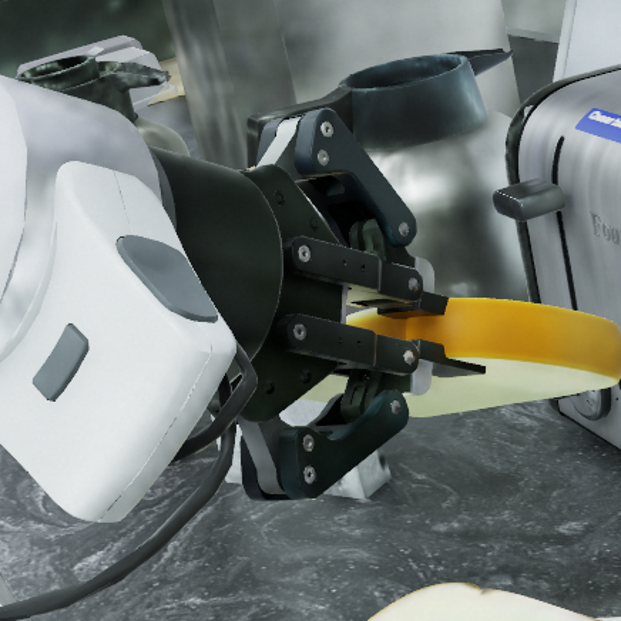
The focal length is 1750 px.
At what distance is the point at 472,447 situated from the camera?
0.975 metres

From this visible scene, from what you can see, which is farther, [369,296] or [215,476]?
[369,296]

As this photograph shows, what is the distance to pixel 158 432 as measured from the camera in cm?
44.8

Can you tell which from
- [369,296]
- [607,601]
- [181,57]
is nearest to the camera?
[369,296]

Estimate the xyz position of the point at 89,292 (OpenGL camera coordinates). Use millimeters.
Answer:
(-57, 5, -452)

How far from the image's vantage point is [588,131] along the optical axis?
0.861 meters

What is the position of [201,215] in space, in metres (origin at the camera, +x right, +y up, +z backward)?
(-0.032, 0.027, -0.506)

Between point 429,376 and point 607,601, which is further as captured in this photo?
point 607,601

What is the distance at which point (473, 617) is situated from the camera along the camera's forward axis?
72.9cm

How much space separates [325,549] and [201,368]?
0.466m

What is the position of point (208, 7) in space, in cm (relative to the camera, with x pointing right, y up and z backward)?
(-7.5, 22.2, -128.3)

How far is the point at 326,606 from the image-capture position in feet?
2.748

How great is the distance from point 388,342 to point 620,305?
29.2 cm

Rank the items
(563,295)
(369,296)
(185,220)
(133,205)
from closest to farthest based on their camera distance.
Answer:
1. (133,205)
2. (185,220)
3. (369,296)
4. (563,295)

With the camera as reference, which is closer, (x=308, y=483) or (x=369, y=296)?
(x=308, y=483)

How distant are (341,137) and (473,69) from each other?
0.592 m

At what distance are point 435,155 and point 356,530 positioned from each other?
301mm

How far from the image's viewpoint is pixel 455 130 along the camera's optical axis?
1.127m

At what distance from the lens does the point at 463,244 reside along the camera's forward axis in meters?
1.113

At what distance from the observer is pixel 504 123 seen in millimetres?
1154

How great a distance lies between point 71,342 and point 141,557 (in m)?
0.066

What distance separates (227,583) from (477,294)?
0.322 meters

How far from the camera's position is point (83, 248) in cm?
45.3
